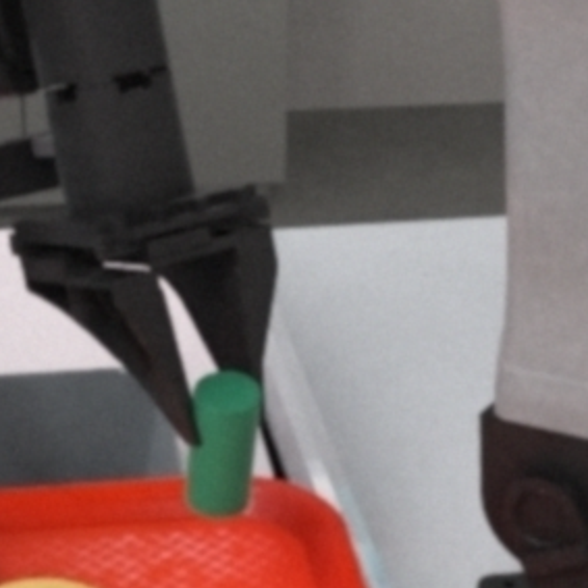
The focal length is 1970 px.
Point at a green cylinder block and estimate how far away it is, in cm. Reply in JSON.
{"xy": [219, 393], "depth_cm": 83.2}
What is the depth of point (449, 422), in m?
1.131
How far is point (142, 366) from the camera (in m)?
0.852
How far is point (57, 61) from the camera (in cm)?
82.4
